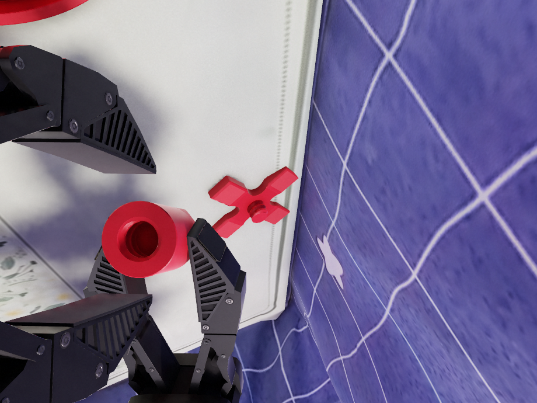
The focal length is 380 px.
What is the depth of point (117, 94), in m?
0.156
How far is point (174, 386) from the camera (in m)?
0.285
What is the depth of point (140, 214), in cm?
20.8
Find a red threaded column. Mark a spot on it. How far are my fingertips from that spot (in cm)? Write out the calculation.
Where the fingertips would meet: at (133, 233), depth ≈ 19.9 cm
Red threaded column: at (130, 250), depth ≈ 21.7 cm
Forward = object depth - fingertip depth = 21.7 - 19.9 = 1.8 cm
Right of the fingertips ≈ -0.9 cm
Down from the fingertips ≈ 1.0 cm
Straight-line distance = √(forward² + right² + down²) = √(1.8² + (-0.9)² + 1.0²) = 2.2 cm
